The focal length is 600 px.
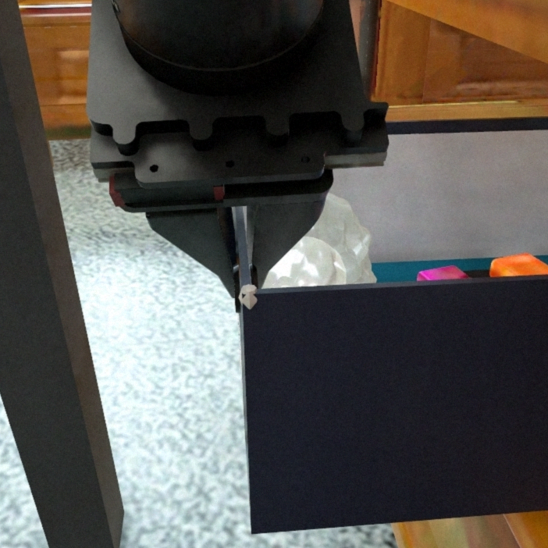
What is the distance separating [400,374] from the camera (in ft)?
0.600

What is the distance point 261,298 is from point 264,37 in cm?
6.8

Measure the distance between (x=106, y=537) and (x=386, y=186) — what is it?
0.373 metres

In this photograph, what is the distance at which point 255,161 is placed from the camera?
6.23 inches

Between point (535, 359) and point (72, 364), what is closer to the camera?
point (535, 359)

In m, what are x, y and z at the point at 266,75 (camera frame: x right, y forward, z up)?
(-0.002, 0.156, 0.052)

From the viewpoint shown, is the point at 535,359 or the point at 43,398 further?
the point at 43,398

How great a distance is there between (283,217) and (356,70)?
0.152 ft

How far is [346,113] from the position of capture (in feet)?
0.517

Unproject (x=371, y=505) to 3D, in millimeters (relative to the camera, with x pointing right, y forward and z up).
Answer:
(34, 210, -81)

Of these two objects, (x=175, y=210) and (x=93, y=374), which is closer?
(x=175, y=210)

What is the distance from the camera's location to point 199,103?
0.158m

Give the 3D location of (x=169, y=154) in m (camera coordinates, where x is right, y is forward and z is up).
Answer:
(-0.028, 0.159, 0.032)

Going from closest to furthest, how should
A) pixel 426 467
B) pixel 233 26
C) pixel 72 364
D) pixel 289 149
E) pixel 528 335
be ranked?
pixel 233 26, pixel 289 149, pixel 528 335, pixel 426 467, pixel 72 364

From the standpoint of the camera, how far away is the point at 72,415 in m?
0.431

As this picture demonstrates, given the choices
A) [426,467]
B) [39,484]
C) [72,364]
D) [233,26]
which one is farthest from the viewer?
[39,484]

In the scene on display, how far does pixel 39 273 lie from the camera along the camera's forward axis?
37.1cm

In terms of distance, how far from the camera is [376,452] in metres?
0.198

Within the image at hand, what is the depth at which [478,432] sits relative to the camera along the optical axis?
198mm

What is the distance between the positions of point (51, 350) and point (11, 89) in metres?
0.171

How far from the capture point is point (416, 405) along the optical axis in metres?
0.189

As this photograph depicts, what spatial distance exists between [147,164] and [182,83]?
0.023m
